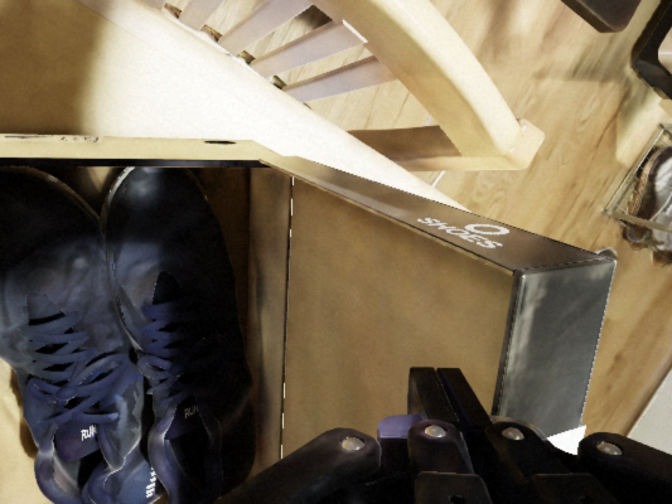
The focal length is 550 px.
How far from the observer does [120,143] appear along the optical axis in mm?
382

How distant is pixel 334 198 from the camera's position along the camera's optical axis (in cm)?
30.2

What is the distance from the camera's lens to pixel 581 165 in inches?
61.82

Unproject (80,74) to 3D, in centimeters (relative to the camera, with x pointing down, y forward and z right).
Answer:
(-13.0, 40.0, -18.8)

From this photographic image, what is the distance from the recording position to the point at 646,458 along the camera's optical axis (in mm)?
112

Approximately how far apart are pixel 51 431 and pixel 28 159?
0.200 meters

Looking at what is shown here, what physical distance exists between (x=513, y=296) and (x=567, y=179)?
156.1 centimetres

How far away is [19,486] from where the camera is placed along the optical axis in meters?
0.471

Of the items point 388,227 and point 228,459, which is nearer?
point 388,227

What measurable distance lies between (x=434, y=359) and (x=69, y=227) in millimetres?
283

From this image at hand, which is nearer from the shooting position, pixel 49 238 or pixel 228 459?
pixel 49 238

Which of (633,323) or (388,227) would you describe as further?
(633,323)

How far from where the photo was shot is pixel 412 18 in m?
0.366

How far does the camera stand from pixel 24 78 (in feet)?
1.273

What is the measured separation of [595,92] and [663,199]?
360mm

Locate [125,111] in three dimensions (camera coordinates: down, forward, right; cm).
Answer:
(-10.8, 41.7, -16.1)

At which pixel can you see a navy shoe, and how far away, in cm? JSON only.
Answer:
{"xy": [164, 237], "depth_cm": 39.8}

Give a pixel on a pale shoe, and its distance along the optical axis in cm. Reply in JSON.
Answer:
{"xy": [668, 164], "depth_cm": 157.3}

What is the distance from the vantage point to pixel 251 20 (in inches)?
20.04
